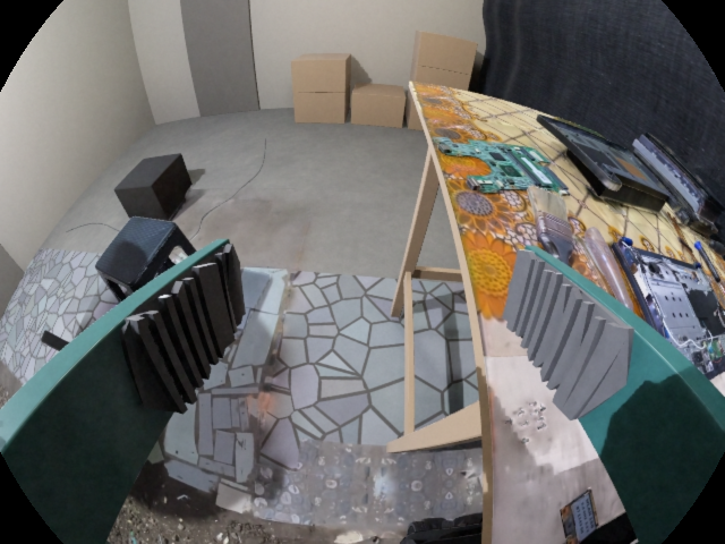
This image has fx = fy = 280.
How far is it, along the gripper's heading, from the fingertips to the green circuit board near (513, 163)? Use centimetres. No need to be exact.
26 centimetres.

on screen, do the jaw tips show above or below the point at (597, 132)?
Below.

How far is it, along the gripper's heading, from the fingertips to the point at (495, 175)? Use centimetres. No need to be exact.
22 centimetres.

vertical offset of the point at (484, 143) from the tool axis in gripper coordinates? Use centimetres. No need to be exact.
Up by 6 centimetres.

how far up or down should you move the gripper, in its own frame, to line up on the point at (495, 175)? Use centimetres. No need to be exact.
Up by 2 centimetres.

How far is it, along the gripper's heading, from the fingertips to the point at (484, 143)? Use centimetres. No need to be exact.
30 centimetres.

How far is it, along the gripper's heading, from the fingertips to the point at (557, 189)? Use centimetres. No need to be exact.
22 centimetres.

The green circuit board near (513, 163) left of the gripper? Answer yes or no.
No.

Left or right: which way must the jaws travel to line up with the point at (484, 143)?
Right.

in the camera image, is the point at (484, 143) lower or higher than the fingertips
Higher.

